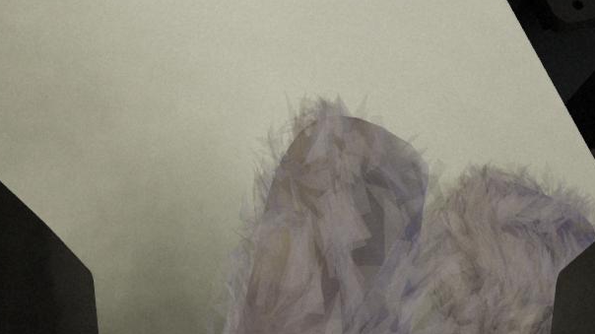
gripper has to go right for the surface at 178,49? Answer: no
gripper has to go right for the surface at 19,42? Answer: no
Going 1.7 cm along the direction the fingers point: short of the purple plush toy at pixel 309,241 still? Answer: yes
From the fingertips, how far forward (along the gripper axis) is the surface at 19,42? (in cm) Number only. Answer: 22.2
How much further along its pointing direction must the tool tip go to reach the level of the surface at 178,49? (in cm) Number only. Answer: 22.7
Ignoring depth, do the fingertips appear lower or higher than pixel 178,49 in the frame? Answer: lower
